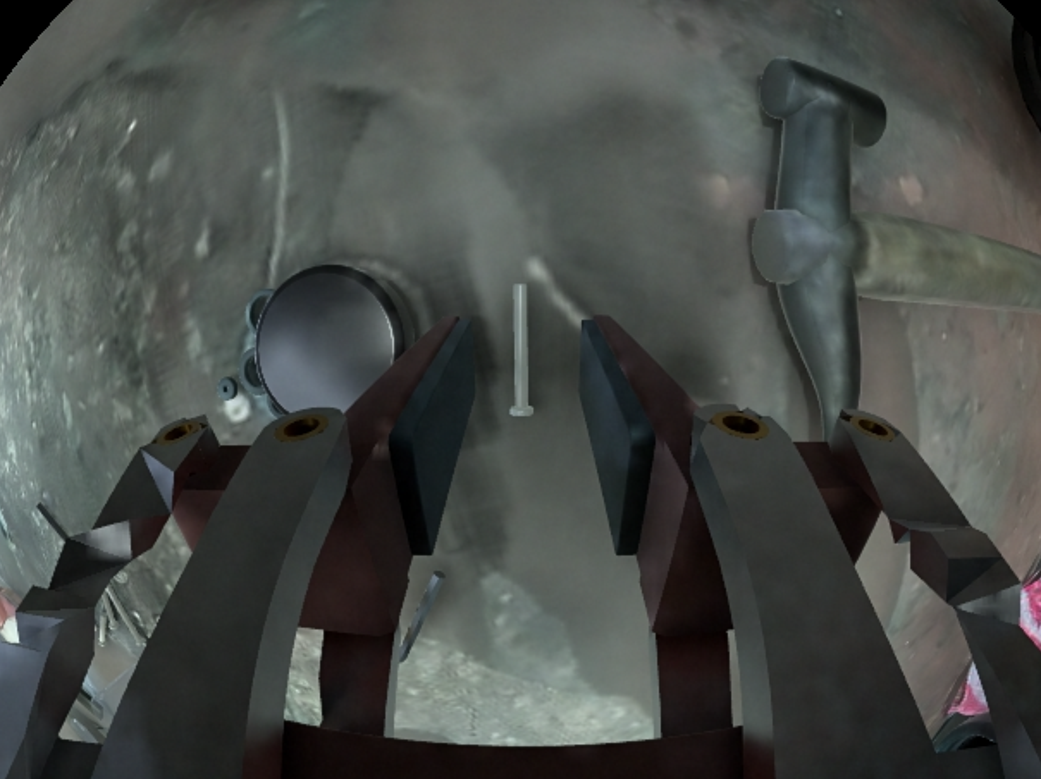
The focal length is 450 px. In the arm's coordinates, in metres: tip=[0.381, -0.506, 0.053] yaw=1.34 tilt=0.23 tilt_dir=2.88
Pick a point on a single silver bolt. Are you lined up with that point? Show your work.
Single silver bolt: at (522, 315)
Going straight down, the gripper lands at: (527, 353)
Gap right in the image ≈ -0.002 m
Gap up in the image ≈ 0.011 m
Image right, in the arm's axes = (cos(yaw), sin(yaw)) = (cos(1.34), sin(1.34)) = (0.229, 0.973)
Image up, in the arm's axes = (-sin(yaw), cos(yaw)) = (-0.973, 0.229)
Move = gap right × image right + gap up × image up = -0.002 × (0.229, 0.973) + 0.011 × (-0.973, 0.229) = (-0.011, 0.001) m
New position = tip + move = (0.381, -0.506) + (-0.011, 0.001) = (0.370, -0.505) m
Length of the move = √((-0.011)² + 0.001²) = 0.011 m
Lined up (within 0.02 m)? 0.011 < 0.02, so yes
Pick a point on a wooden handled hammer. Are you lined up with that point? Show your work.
Wooden handled hammer: at (797, 246)
Going straight down, the gripper lands at: (527, 353)
Gap right in the image ≈ 0.071 m
Gap up in the image ≈ 0.033 m
Image right, in the arm's axes = (cos(yaw), sin(yaw)) = (cos(1.34), sin(1.34)) = (0.229, 0.973)
Image up, in the arm's axes = (-sin(yaw), cos(yaw)) = (-0.973, 0.229)
Move = gap right × image right + gap up × image up = 0.071 × (0.229, 0.973) + 0.033 × (-0.973, 0.229) = (-0.016, 0.077) m
New position = tip + move = (0.381, -0.506) + (-0.016, 0.077) = (0.365, -0.429) m
Length of the move = √((-0.016)² + 0.077²) = 0.079 m
Lined up (within 0.02 m)? 0.079 ≥ 0.02, so no
